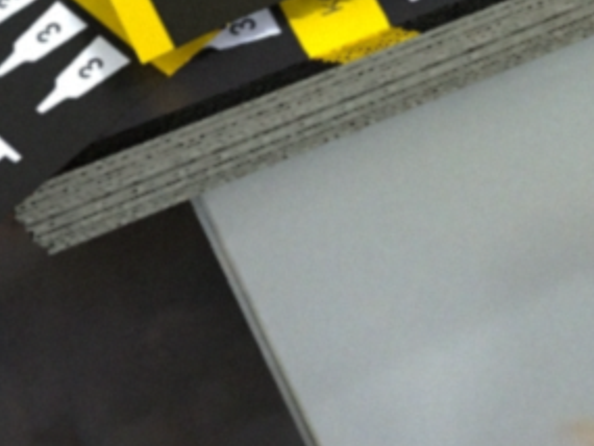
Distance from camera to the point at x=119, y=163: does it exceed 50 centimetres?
no
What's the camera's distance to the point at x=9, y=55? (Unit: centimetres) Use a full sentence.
The estimated depth of the point at x=9, y=55 from the camera is 26 centimetres.
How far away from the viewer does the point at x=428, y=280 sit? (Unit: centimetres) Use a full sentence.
Relative to the camera, the point at x=428, y=280 sits at a depth of 27 centimetres.
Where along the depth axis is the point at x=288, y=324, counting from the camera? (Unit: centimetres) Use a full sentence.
Relative to the camera, the point at x=288, y=324 sits at a depth of 27 centimetres.
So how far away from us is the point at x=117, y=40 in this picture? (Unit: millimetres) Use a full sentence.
The range from the camera to the point at x=117, y=40 is 257 millimetres.
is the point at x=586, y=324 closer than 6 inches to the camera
no
